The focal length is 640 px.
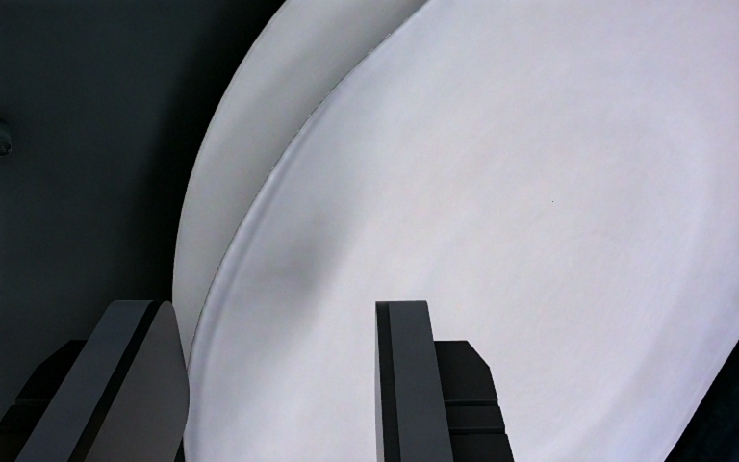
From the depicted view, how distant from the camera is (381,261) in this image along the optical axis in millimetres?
121

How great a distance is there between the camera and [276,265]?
100 millimetres

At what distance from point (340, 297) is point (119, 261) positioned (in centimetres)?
4.1

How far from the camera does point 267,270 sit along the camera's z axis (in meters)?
0.099

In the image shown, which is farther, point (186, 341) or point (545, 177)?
point (545, 177)

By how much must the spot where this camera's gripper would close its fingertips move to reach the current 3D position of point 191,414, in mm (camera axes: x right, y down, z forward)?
(-14, 8, 13)

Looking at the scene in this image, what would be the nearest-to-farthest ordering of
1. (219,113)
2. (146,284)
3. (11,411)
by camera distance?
(11,411), (219,113), (146,284)

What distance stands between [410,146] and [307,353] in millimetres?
41

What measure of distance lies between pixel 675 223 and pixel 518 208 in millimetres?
67

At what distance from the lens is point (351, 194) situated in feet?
0.345

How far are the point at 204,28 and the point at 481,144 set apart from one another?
5.5 cm

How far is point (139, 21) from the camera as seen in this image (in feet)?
0.330

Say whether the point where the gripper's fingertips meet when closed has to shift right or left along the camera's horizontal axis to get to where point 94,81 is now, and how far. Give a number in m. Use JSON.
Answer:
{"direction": "left", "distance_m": 0.030}

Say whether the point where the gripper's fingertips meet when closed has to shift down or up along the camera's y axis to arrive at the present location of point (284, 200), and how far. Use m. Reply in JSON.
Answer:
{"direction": "up", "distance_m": 0.025}

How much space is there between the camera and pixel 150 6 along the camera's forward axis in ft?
0.330

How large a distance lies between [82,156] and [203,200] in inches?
0.88

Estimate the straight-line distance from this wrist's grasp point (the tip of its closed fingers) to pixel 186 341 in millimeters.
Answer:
32

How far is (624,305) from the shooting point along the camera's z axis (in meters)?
0.181

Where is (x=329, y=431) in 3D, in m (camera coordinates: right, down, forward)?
(-0.008, 0.040, 0.129)

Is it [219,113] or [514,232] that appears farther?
[514,232]

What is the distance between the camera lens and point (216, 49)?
109mm

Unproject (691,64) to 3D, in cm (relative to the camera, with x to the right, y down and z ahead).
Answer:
(7.4, -3.8, 14.8)

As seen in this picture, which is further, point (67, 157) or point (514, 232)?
point (514, 232)

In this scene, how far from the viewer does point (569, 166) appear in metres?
0.141

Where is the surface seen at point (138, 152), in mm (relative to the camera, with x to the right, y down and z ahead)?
(-40, -13, 110)

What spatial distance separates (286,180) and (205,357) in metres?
0.029

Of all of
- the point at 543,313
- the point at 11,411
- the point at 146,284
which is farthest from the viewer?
the point at 543,313
